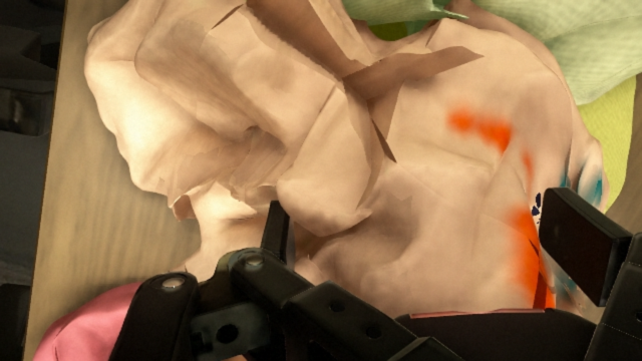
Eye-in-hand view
- What depth would a depth sensor at the camera report for the spot at pixel (120, 273)? In cm, please. A rough figure will do. Return JSON.
- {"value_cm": 26}
- Looking from the camera, how much further away is the spot at pixel (261, 150) than the spot at pixel (399, 88)? In cm, please. A rough figure will do. Return JSON.
- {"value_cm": 3}
- I'd like the distance from the camera to the spot at pixel (161, 100). In cm, please. A rough figure will do. Return JSON.
- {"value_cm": 22}
- Please identify which of the spot at pixel (520, 337) and the spot at pixel (573, 30) is nearest the camera. Return JSON.
- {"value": "spot at pixel (520, 337)"}
- What's the distance to the spot at pixel (555, 320) from the camera position? In cm, please. A rough figure will do. Return JSON.
- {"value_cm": 9}
